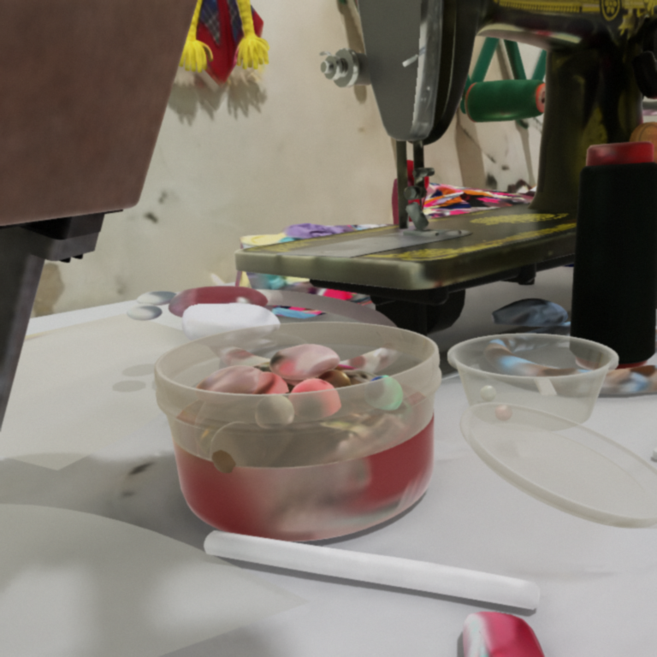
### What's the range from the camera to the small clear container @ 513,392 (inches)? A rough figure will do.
10 inches.

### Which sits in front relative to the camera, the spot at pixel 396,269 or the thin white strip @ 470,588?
The thin white strip @ 470,588.

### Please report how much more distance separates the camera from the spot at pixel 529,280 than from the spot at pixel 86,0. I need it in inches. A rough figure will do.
11 inches.

